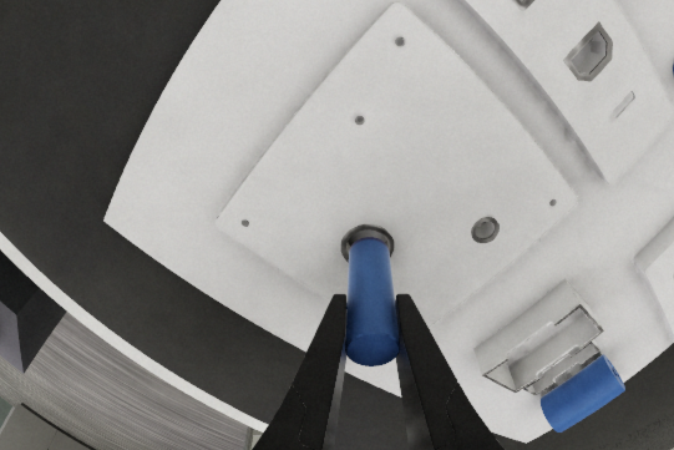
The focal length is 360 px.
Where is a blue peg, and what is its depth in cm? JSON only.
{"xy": [374, 292], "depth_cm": 11.0}
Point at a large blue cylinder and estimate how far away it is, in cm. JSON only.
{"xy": [606, 378], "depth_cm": 18.4}
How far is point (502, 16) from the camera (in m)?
0.10
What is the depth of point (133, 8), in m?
0.11
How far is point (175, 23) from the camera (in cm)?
11.7
